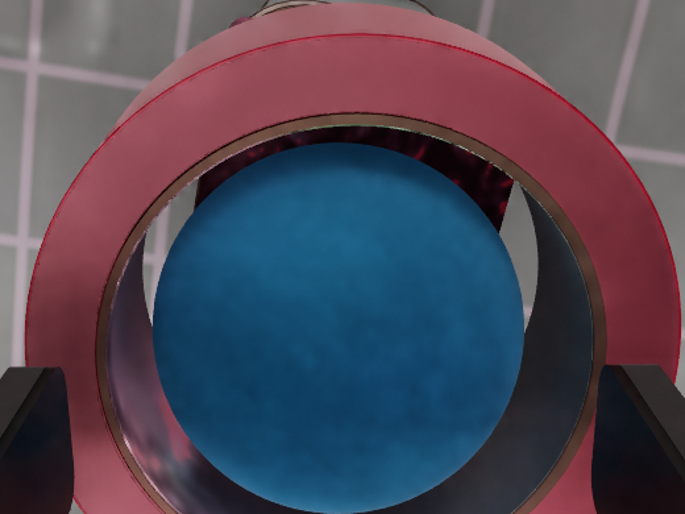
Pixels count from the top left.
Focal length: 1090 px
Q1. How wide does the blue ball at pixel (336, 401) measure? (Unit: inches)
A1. That'd be about 2.2 in.

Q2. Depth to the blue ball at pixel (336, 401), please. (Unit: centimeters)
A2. Roughly 15.3 cm from the viewpoint.

